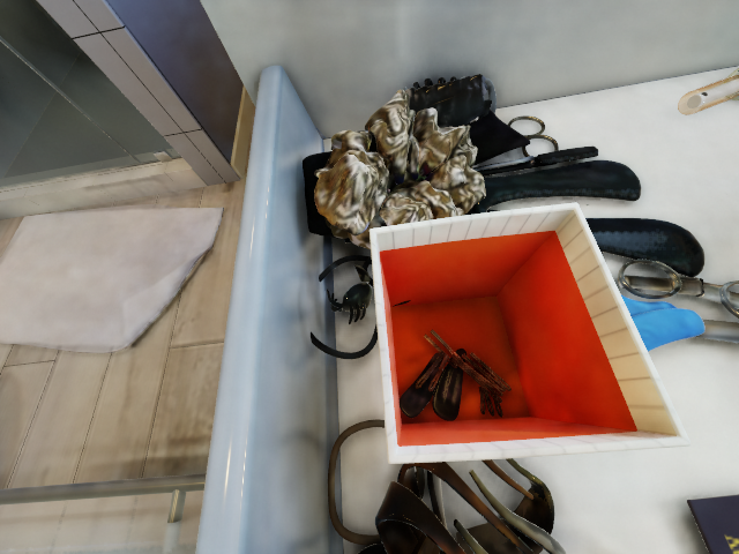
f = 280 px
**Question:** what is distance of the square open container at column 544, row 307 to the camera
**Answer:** Approximately 11.8 centimeters

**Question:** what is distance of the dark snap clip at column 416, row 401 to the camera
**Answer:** Approximately 15.0 centimeters

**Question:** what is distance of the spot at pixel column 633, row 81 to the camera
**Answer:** Approximately 23.0 centimeters

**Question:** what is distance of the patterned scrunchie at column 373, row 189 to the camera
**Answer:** Approximately 14.7 centimeters

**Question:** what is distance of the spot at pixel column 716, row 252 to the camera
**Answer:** Approximately 16.9 centimeters

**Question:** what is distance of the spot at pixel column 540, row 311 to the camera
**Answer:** Approximately 12.1 centimeters

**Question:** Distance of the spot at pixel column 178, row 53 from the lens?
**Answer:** Approximately 85.8 centimeters

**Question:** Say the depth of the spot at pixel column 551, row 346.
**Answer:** Approximately 11.6 centimeters

